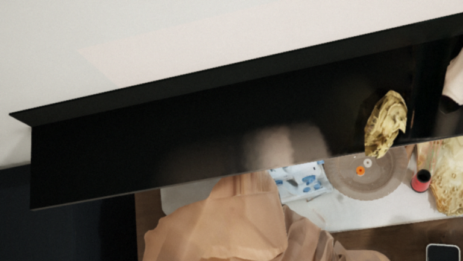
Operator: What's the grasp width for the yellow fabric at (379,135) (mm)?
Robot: 71
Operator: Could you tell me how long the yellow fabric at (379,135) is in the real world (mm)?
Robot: 148
